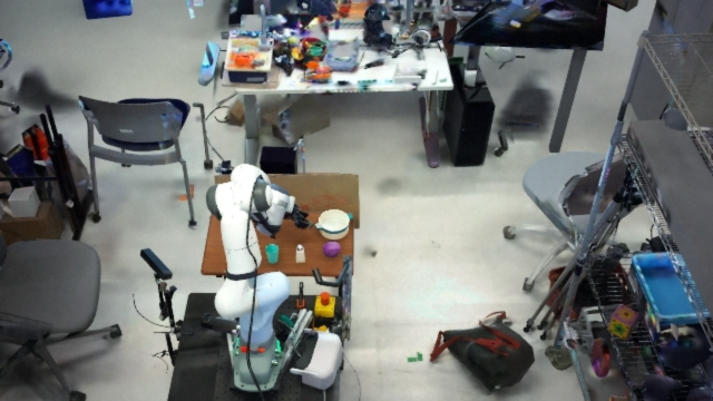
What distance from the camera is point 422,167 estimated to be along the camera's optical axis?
16.292 ft

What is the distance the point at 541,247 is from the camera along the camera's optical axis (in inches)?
177.70

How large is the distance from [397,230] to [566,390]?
48.97 inches

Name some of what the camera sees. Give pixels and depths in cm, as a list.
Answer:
- white pot (329, 221): 358.0 cm
- yellow box (323, 306): 324.4 cm

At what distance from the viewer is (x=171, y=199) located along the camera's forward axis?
4.766 metres

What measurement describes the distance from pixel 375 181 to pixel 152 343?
1569mm

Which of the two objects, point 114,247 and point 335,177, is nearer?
point 335,177

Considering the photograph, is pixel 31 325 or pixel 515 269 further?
pixel 515 269

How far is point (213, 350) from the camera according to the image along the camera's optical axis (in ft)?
10.373

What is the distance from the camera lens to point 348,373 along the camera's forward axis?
3.926 m

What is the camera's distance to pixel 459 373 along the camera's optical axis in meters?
3.933

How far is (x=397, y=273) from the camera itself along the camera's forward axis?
437.2cm

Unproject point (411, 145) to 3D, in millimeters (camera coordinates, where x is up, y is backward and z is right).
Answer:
(329, -5110, 329)

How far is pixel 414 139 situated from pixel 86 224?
194.6cm

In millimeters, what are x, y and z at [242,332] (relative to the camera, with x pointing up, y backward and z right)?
(-450, -2926, -390)

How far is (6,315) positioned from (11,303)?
0.208ft

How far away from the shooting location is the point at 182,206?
472.7cm

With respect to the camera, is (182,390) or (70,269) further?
(70,269)
